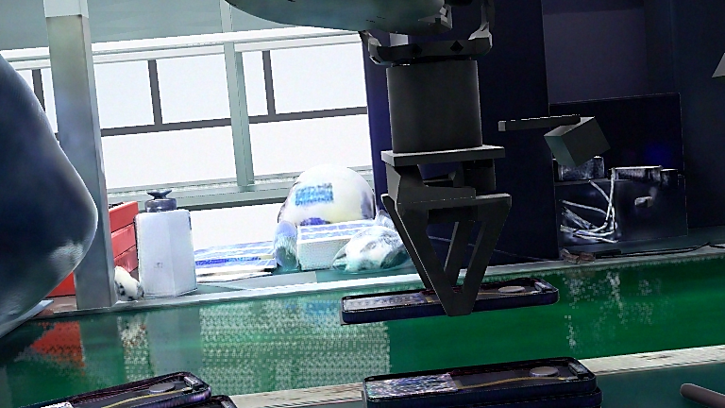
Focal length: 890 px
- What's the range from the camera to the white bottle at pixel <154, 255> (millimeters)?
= 1077
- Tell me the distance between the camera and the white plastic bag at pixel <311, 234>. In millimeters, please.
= 1277
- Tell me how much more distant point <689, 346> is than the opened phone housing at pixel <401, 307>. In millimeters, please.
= 137
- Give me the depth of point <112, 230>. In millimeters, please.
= 1272
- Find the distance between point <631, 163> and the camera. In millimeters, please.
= 1264
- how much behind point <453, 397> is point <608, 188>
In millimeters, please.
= 695
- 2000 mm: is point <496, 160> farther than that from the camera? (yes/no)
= no
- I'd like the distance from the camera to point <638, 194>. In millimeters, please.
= 1210
